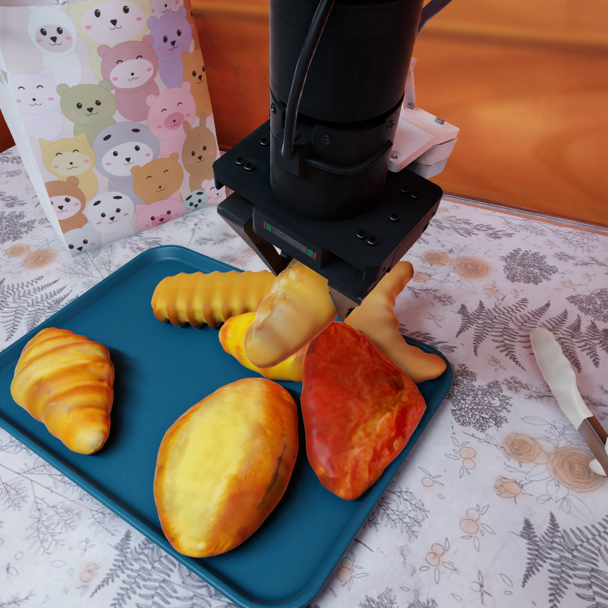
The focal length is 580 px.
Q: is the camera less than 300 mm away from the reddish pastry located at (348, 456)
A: No.
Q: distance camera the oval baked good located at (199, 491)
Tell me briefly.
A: Estimated at 395 mm.
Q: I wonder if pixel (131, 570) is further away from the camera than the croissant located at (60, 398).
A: No.
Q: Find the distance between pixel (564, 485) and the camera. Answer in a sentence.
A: That's 432 mm.
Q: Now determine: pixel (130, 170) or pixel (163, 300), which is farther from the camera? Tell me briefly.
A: Pixel (130, 170), by depth.
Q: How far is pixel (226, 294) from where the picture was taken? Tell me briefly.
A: 555 mm or so.
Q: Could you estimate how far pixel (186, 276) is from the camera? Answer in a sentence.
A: That's 579 mm.
